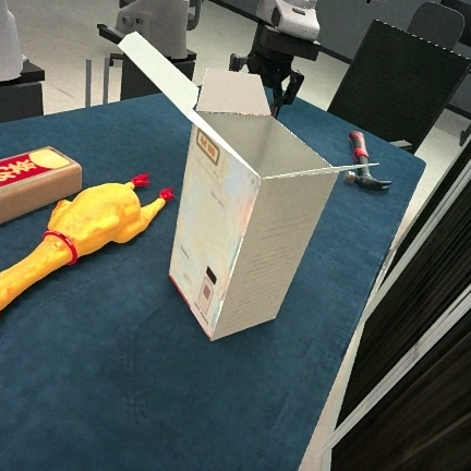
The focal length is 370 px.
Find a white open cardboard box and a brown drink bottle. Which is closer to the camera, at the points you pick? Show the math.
White open cardboard box: at (252, 179), depth ≈ 27.2 cm
Brown drink bottle: at (19, 185), depth ≈ 41.2 cm
Depths: 27.2 < 41.2
Answer: white open cardboard box
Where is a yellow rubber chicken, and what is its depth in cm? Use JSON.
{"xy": [89, 226], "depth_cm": 39.3}
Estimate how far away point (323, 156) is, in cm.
84.9
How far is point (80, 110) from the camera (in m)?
0.67
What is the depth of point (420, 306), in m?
0.93
